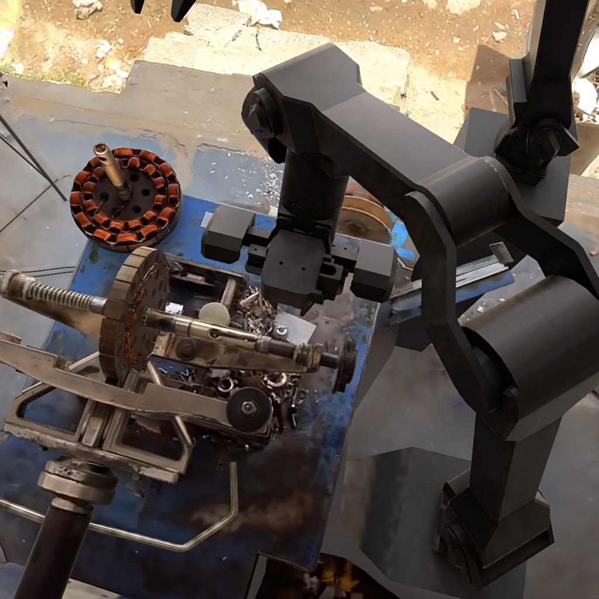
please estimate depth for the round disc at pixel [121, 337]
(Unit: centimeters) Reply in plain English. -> The z-distance from the camera to the round disc at pixel [121, 337] is 46.4 centimetres.
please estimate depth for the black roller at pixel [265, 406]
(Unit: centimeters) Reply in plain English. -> The z-distance from the camera to the black roller at pixel [265, 406] is 43.1 centimetres.
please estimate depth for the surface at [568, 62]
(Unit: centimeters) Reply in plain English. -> The z-distance from the camera to the surface at [568, 62] is 54.2 centimetres.
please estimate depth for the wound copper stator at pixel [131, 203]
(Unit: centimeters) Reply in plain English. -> The z-distance from the camera to the wound copper stator at pixel [131, 203] is 67.4 centimetres.
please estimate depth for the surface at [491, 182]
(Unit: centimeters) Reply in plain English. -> The z-distance from the camera to the surface at [491, 182] is 28.3 centimetres.
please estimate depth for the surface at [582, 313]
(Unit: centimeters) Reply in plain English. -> The z-distance from the camera to the surface at [582, 313] is 27.7 centimetres.
